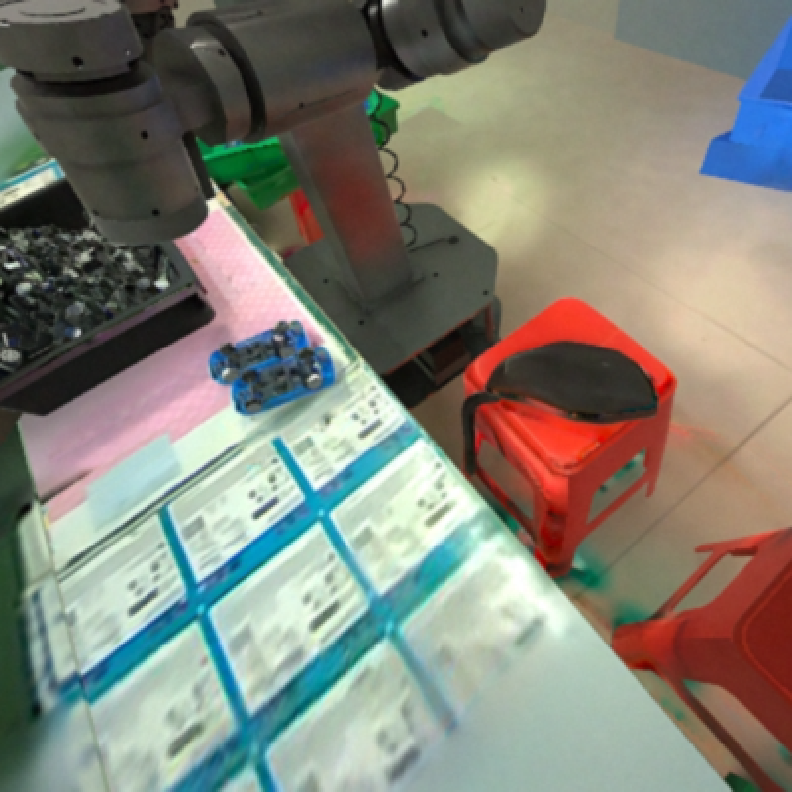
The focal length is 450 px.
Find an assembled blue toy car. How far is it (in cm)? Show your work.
Position in the image: (311, 365)
Endpoints: (229, 399), (332, 361)
Apparent size = √((332 - 229)² + (399 - 361)²) = 110 px
Physical size ≈ 13.6 cm
Depth = focal length · physical size / apparent size = 450 · 13.6 / 110 = 55.6 cm
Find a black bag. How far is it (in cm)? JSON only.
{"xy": [559, 391], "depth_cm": 73.3}
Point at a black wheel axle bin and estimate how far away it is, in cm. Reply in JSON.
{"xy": [143, 323], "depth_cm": 59.9}
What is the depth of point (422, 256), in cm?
115.3
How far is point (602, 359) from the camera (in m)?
0.76
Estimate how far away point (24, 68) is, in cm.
20.7
